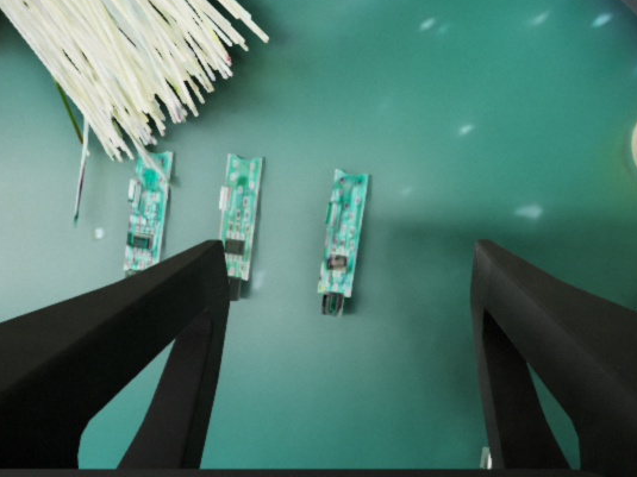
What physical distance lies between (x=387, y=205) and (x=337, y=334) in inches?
1.41

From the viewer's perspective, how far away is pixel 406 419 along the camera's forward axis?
17.1 cm

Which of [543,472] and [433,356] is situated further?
[433,356]

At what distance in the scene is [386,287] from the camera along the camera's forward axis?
16.8cm

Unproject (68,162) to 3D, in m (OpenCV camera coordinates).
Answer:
(-0.063, -0.019, 0.173)

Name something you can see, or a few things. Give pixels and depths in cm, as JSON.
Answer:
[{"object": "loose circuit board", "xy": [332, 277], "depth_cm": 16.8}, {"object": "small green circuit board", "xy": [232, 239], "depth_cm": 16.9}]

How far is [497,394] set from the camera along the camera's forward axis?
107mm

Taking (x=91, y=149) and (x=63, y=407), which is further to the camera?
(x=91, y=149)

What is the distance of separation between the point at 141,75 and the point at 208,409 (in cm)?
7.7

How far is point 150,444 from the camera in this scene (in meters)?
0.107

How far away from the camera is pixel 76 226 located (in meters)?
0.168

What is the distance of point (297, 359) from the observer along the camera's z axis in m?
0.172

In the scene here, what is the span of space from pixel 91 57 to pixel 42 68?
0.025 m

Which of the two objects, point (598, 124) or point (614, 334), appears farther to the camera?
point (598, 124)

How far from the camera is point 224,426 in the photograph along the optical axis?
175mm

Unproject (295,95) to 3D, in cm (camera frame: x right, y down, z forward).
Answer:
(-0.6, -3.6, 16.6)

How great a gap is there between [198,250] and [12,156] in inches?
3.32

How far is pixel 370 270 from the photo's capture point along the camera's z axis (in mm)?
168
